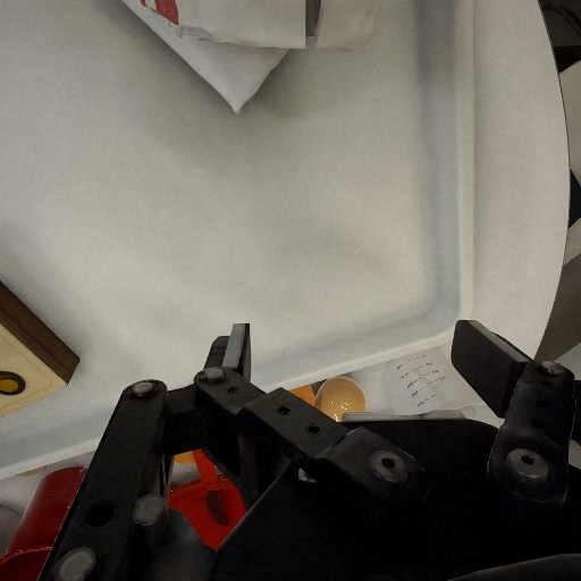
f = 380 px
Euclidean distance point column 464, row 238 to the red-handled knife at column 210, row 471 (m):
0.300
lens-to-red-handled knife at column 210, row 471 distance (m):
0.350
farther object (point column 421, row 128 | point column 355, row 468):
point column 421, row 128
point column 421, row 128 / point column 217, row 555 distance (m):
0.277
